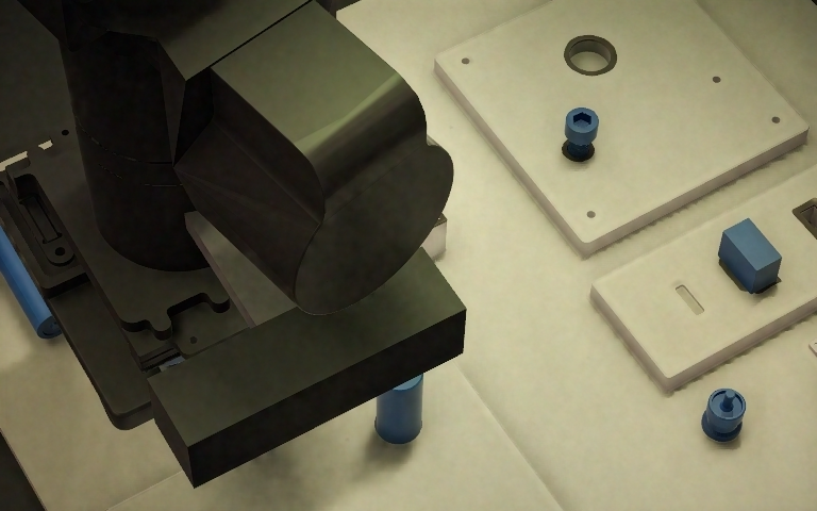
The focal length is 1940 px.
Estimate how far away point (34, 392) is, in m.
0.715
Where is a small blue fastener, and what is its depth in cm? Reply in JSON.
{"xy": [578, 121], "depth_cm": 76.1}
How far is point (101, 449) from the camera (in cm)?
70.1
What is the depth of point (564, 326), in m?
0.734
